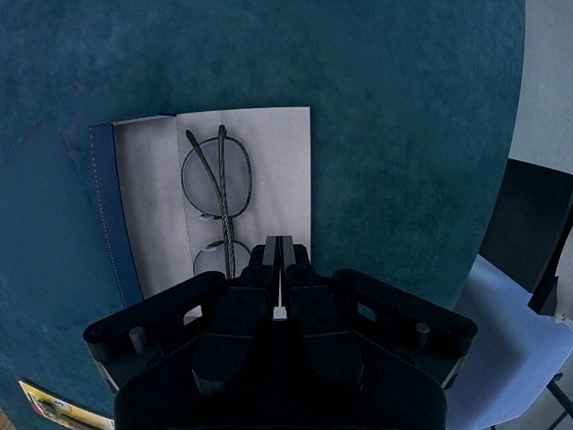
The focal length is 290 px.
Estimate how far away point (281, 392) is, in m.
0.058
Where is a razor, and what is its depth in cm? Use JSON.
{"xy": [60, 412], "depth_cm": 25.1}
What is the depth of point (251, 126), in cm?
17.0
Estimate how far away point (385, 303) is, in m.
0.089
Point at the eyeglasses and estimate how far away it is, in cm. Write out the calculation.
Location: (199, 184)
Endpoints: (189, 201), (249, 201)
Size in pixels = 249 - 189 = 60 px
True size ≈ 3.9 cm
Depth = focal length * true size / size in pixels = 290 * 3.9 / 60 = 18.9 cm
